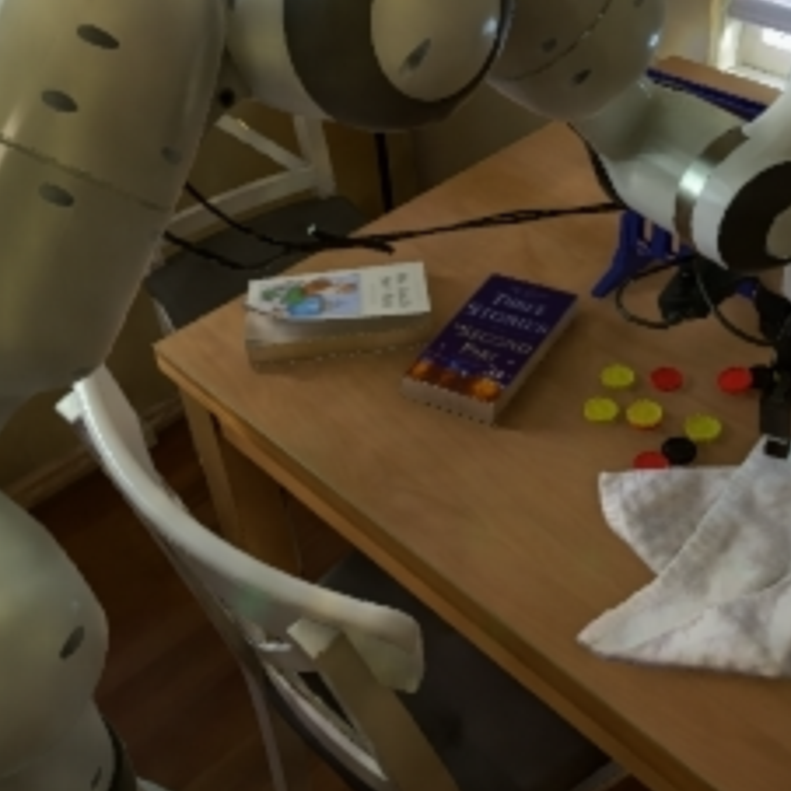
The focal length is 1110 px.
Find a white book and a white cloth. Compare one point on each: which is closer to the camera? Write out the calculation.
White book: pixel (400, 313), depth ≈ 114.1 cm
White cloth: pixel (736, 551), depth ≈ 91.5 cm
Compare the depths: 91.5 < 114.1
Closer to the camera: white cloth
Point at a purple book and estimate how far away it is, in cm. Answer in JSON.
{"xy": [502, 316], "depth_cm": 114.8}
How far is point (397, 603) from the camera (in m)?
1.24
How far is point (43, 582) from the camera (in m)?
0.43
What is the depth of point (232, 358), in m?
1.18
